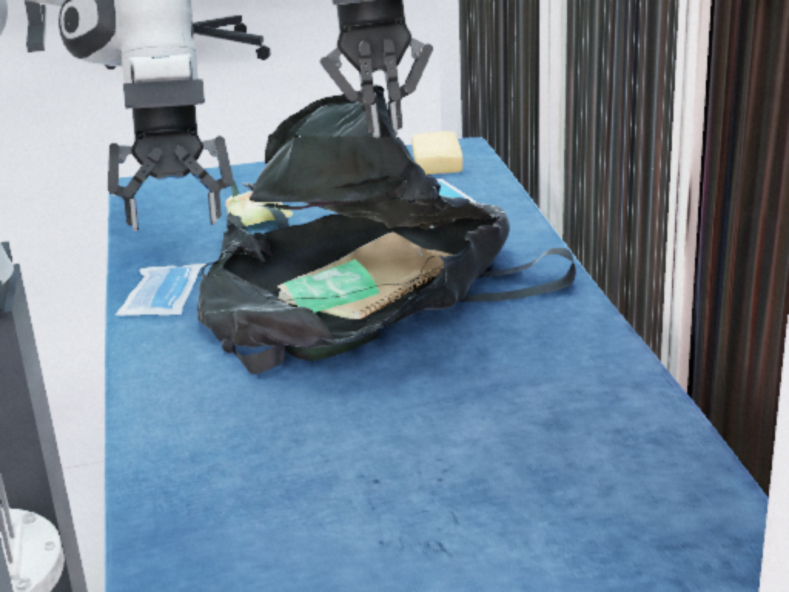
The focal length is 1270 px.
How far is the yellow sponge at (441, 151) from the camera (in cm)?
189.1
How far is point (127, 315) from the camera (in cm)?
153.5
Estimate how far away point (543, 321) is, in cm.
146.9
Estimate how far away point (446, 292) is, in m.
1.41
